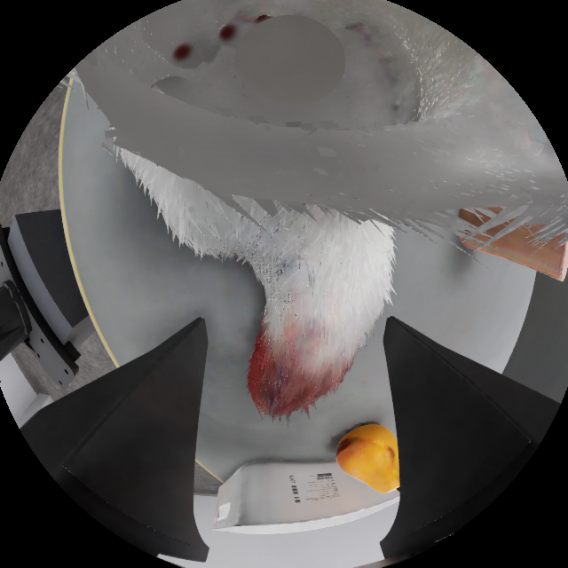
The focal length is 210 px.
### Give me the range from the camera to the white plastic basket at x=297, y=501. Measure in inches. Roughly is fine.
5 inches

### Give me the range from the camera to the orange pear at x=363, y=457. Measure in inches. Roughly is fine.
6 inches

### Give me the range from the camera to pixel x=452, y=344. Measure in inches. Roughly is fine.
7 inches

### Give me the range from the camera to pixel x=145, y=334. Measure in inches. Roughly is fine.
5 inches

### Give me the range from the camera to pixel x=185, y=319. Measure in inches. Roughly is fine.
5 inches

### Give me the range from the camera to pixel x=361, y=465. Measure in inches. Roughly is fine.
5 inches

